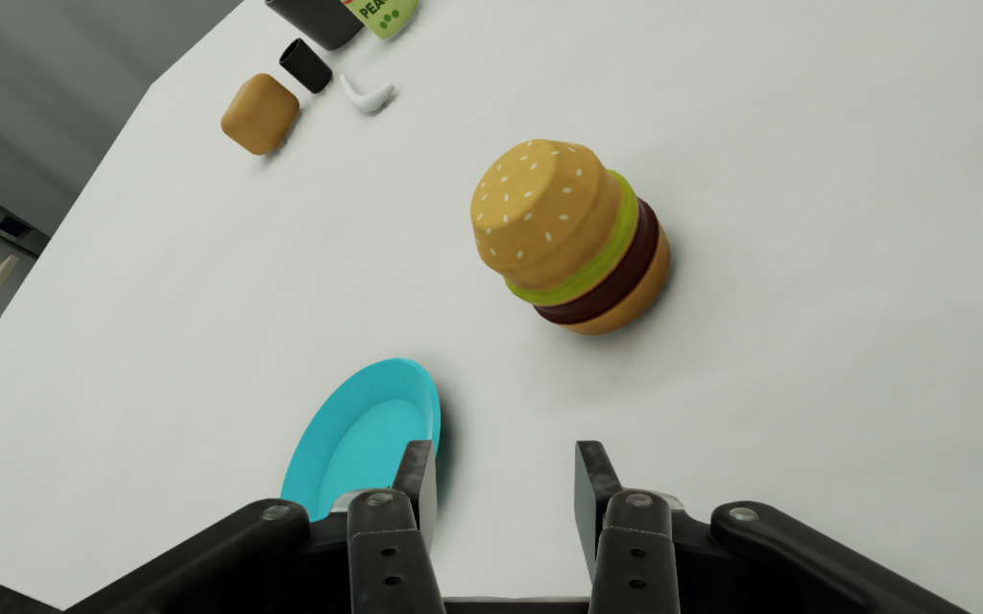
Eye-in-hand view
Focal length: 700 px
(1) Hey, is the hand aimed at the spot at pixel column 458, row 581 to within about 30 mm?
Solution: No.
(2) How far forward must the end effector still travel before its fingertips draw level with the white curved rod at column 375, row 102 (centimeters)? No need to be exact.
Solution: 34 cm.
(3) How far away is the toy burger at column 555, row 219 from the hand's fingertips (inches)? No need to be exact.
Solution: 3 in.
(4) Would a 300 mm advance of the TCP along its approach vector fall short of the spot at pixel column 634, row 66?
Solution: No.
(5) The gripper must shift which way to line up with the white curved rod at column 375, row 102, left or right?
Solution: Left.
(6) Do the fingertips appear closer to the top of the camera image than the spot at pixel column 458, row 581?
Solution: Yes.
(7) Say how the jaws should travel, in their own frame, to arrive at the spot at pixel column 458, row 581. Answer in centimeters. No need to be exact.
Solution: 1 cm to the left, 5 cm down and 4 cm forward.
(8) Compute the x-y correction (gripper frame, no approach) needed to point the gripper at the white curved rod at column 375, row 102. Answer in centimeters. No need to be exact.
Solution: 9 cm to the left and 14 cm up.
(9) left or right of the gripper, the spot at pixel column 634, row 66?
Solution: Right.
